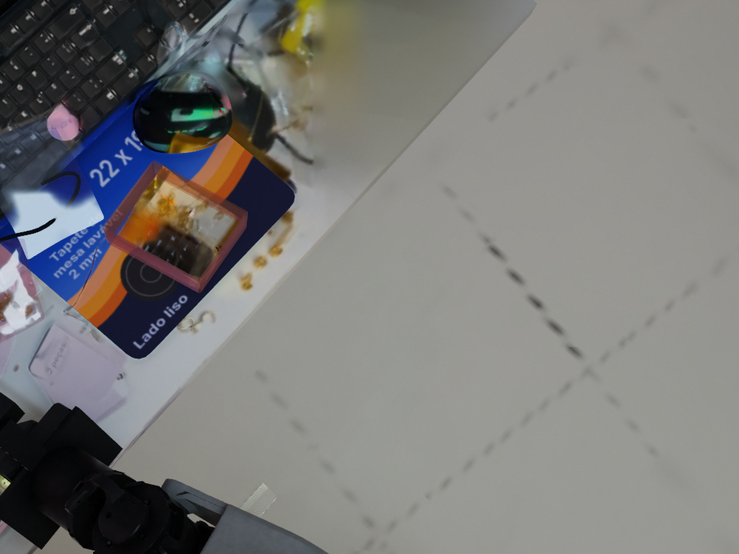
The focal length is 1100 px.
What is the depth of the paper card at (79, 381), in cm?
99.5
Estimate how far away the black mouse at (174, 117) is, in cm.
106.6
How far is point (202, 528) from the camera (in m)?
0.824
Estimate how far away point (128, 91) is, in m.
1.052
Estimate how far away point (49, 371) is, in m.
0.987
